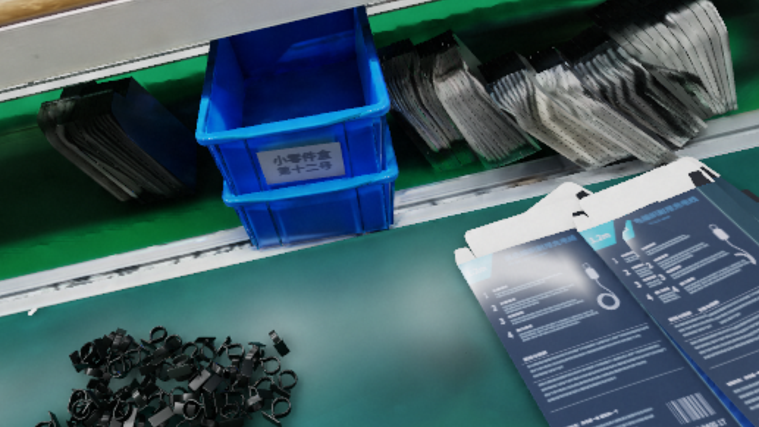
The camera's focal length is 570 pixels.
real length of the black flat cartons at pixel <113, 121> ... 154 mm.
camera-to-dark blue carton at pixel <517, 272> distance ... 406 mm.
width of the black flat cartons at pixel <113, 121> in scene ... 95 mm.
